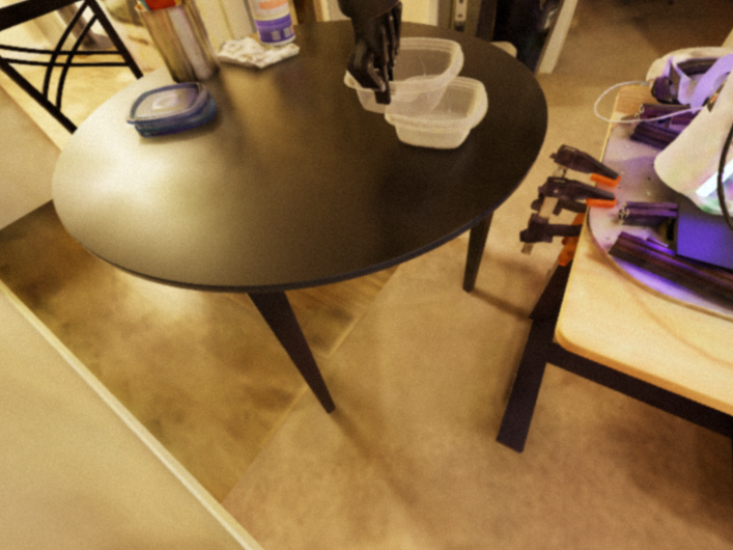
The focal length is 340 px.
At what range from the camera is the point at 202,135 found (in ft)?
2.356

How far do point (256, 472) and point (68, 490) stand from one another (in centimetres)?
54.8

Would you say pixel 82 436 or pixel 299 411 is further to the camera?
pixel 299 411

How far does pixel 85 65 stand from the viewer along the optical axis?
49.99 inches

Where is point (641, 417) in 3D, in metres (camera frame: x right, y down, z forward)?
(0.816, 0.422, 0.994)

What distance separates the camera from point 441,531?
883 millimetres

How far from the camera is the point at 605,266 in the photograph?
463 mm

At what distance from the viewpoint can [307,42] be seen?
0.995m

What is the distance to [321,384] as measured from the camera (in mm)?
915

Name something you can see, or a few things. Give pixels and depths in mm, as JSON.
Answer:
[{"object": "metal utensil holder", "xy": [182, 64], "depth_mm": 848}, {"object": "black chair", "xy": [15, 12], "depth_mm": 1087}, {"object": "mottled cloth", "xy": [252, 58], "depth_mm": 893}, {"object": "blue plastic container", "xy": [170, 100], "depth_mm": 771}]

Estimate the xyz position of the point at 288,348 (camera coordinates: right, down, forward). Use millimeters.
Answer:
(-161, 151, 704)

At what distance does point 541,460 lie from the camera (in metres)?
0.955

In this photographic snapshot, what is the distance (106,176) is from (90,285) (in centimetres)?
114.3

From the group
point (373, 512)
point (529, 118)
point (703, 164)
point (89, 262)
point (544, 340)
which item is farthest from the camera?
point (89, 262)

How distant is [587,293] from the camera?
0.442 m

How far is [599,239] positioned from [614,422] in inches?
31.97

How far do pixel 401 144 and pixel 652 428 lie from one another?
108.8 centimetres

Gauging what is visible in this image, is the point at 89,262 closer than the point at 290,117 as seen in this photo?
No
